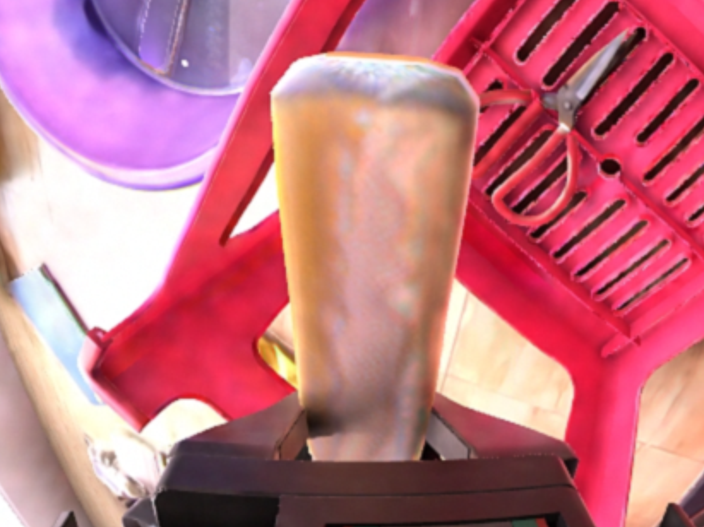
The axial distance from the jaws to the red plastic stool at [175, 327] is 12.7 cm.
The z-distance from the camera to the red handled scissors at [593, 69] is 33.1 cm.
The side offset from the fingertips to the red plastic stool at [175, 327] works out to 9.5 cm left.
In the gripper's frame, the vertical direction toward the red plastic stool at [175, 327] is down.
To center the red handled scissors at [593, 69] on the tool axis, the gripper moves 15.7 cm right and 11.3 cm up.
